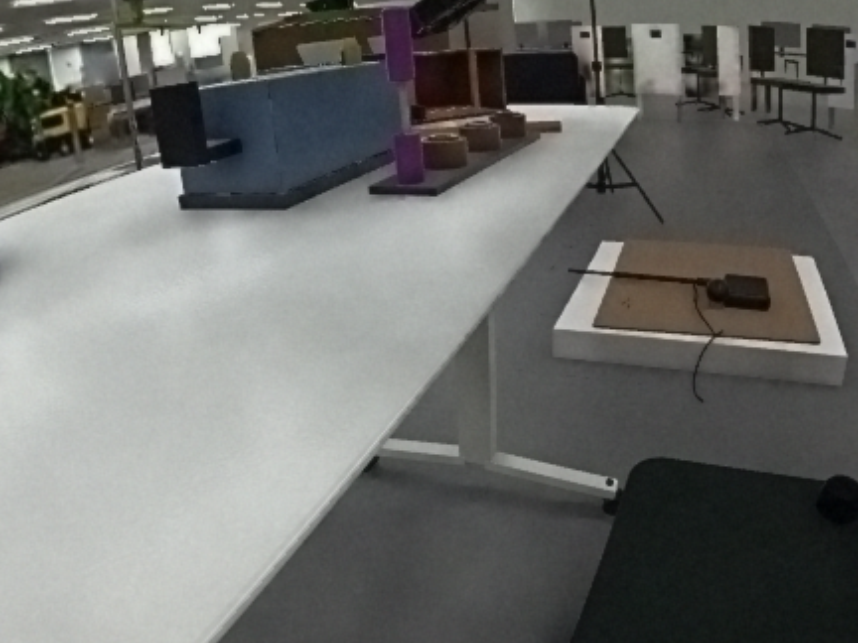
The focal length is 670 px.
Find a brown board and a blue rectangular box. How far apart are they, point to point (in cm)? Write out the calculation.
Brown board: at (676, 304), depth ~ 190.0 cm
Blue rectangular box: at (271, 120), depth ~ 49.2 cm
Gap across the image ~ 103.9 cm
Depth gap = 190.0 - 49.2 = 140.8 cm
Straight-line distance = sqrt(gap across the image**2 + depth gap**2) = sqrt(103.9**2 + 140.8**2) = 175.0 cm
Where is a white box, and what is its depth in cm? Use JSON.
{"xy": [747, 362], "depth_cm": 163.9}
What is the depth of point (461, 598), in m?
1.132
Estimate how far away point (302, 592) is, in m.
1.193
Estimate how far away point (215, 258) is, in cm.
42.1
